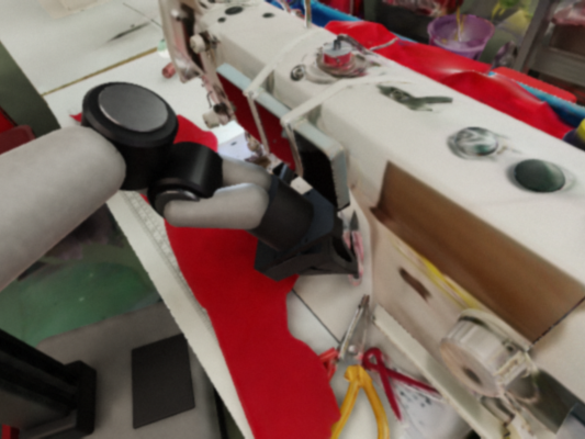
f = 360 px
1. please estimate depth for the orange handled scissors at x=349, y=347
about 14 inches
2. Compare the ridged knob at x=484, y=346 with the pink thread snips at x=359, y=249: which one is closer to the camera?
the ridged knob
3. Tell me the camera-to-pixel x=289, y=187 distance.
about 13 inches
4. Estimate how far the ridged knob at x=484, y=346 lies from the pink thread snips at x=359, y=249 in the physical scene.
about 8 inches
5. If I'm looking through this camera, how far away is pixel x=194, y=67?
about 15 inches
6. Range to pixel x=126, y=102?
about 10 inches
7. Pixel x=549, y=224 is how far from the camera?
about 7 inches
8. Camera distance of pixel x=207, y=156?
about 12 inches
